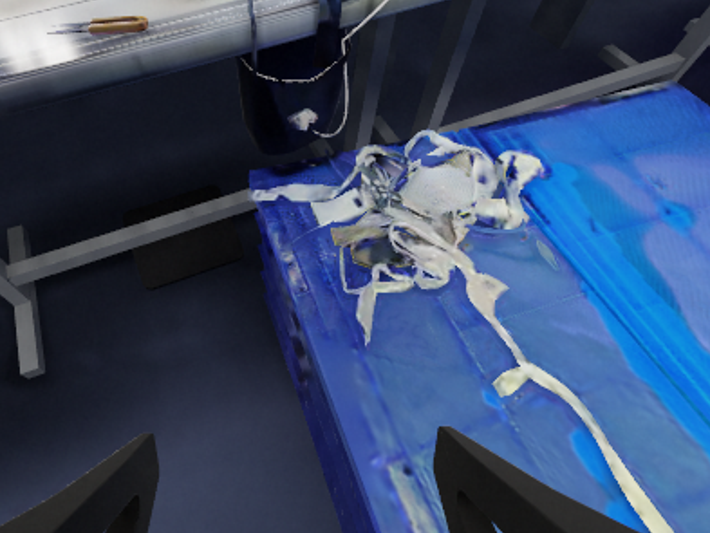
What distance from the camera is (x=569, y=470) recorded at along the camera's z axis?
0.499 metres

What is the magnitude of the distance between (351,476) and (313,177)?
440mm

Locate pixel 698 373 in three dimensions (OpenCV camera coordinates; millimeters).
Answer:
(388, 130, 587)

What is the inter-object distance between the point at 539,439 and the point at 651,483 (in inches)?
4.37

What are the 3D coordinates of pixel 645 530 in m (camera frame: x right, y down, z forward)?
(0.279, 0.267, 0.480)

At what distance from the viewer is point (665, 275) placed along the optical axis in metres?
0.662

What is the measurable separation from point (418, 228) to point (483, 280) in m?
0.114

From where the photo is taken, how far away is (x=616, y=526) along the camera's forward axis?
6.7 cm

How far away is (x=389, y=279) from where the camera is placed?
1.963ft

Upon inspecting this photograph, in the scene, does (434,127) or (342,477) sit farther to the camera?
(434,127)

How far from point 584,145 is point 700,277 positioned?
25.9 cm

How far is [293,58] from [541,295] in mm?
471

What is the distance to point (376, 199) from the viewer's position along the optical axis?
0.668 meters

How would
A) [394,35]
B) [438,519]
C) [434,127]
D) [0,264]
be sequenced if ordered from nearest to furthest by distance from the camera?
[438,519] → [0,264] → [434,127] → [394,35]

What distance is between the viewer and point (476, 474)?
8.9 centimetres

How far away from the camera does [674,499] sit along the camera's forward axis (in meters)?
0.502

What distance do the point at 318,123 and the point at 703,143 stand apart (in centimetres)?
62.6

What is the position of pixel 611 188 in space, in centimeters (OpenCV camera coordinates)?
(36.9, -11.3, 74.2)

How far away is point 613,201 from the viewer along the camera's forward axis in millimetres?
727

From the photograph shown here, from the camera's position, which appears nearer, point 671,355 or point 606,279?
point 671,355

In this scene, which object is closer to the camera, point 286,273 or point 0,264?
point 286,273

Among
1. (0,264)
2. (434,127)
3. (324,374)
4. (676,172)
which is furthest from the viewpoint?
(434,127)

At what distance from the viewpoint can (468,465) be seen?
9.2 cm
